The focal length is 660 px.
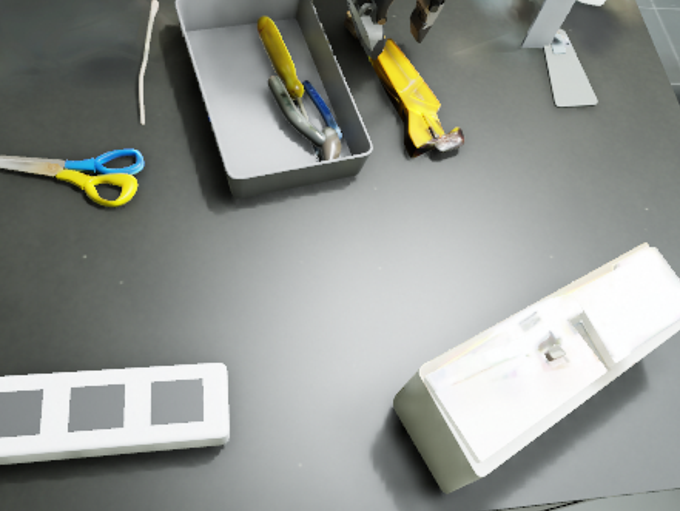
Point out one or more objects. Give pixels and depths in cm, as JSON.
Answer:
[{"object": "white box", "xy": [541, 354], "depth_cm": 45.6}, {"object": "soldering iron stand", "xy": [563, 94], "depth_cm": 69.2}, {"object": "yellow screwdriver", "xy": [282, 62], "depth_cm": 63.0}, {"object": "pliers", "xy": [330, 141], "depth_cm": 59.5}]

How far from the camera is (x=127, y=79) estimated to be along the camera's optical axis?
0.621 metres

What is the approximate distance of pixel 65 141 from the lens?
1.905ft

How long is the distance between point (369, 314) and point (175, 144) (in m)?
0.233

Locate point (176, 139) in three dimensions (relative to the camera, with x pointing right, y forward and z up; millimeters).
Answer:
(-147, 598, 104)

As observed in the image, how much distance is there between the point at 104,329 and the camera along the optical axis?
50.9 cm

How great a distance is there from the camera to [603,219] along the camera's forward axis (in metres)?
0.629

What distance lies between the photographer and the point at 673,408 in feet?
1.799

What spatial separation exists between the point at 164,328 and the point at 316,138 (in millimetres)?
215

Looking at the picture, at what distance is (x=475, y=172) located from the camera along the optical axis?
633mm

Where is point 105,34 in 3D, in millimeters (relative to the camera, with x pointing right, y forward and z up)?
(-225, 642, 212)

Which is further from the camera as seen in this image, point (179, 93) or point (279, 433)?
point (179, 93)

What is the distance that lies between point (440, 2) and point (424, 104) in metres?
0.092

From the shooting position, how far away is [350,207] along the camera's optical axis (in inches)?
23.34

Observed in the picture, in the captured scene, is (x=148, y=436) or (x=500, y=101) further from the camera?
(x=500, y=101)

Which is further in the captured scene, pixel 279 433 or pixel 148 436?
pixel 279 433

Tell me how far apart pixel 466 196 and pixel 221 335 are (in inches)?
10.33

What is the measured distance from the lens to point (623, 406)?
542 mm
